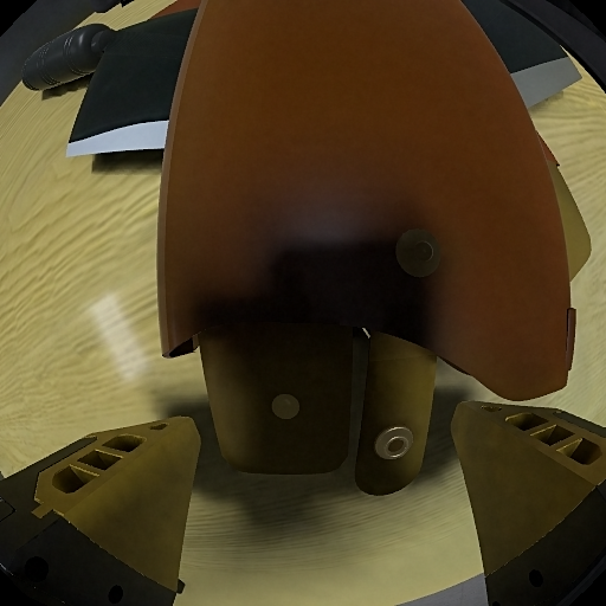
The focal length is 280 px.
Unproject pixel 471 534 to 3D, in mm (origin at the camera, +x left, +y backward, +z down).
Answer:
(-118, -120, 162)

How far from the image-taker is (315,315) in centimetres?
5.6

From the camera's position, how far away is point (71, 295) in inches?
4.61

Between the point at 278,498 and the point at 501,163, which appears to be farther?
the point at 278,498

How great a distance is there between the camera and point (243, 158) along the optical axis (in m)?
0.06

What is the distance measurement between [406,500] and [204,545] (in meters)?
0.14

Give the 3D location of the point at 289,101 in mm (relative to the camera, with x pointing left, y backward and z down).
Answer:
(3, -57, -51)

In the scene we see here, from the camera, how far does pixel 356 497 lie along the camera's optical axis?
119 millimetres

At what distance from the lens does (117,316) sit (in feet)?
0.38

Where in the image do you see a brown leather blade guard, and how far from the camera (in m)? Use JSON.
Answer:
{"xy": [392, 115], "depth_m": 0.055}

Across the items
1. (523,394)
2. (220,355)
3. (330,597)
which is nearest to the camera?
(523,394)

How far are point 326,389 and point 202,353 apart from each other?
3.9 centimetres

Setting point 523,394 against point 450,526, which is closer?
point 523,394

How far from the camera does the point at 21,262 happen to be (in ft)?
0.39

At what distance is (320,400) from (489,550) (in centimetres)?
7.8

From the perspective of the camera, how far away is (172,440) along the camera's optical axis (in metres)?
0.07

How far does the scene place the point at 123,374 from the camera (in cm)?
11.9

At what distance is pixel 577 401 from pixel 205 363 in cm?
21.1
